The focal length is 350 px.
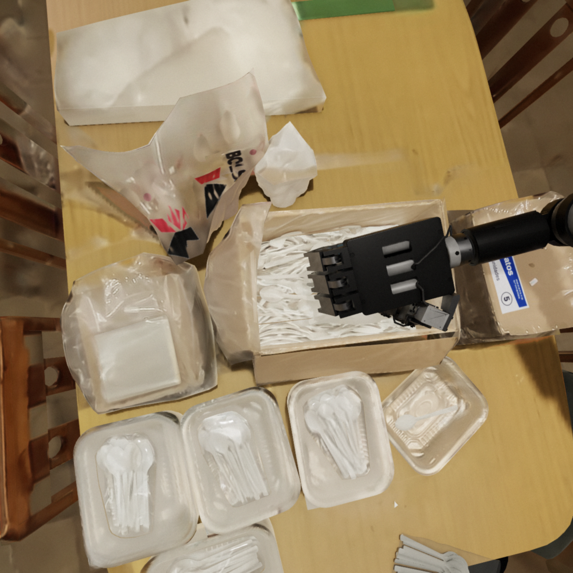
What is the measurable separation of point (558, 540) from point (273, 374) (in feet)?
3.206

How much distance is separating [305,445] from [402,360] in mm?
205

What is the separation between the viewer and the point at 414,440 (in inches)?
24.97

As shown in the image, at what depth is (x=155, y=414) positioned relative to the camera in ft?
1.694

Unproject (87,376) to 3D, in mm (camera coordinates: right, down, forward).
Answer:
(-288, 131, 506)

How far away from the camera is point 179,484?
54.0 cm

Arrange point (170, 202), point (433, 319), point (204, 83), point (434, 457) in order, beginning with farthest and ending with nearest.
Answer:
point (204, 83) > point (434, 457) > point (170, 202) > point (433, 319)

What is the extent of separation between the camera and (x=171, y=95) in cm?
63.7

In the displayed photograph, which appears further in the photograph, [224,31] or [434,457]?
[224,31]

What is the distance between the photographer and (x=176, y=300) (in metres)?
0.545

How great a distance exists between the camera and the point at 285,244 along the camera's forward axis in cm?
61.5

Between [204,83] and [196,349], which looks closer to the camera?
[196,349]

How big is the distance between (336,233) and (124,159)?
0.350 metres

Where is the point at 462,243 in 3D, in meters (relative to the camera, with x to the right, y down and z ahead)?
(0.221, -0.054, 0.438)

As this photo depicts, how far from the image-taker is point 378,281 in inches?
17.64

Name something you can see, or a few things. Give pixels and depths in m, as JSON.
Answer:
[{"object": "clear container", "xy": [416, 395], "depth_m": 0.648}, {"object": "large cardboard box", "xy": [239, 284], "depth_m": 0.486}, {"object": "spoons", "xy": [345, 452], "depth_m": 0.549}]

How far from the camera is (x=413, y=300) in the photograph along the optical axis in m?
0.451

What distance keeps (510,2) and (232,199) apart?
84.6 cm
